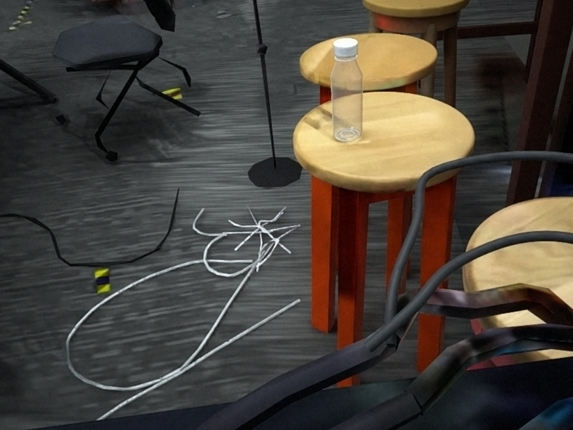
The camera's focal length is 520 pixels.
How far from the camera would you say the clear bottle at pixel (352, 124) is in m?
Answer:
0.91 meters.
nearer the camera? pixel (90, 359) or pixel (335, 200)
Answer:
Pixel (335, 200) is closer to the camera.
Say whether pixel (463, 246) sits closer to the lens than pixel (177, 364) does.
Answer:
No
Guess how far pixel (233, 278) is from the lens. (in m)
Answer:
Depth: 1.60 meters.
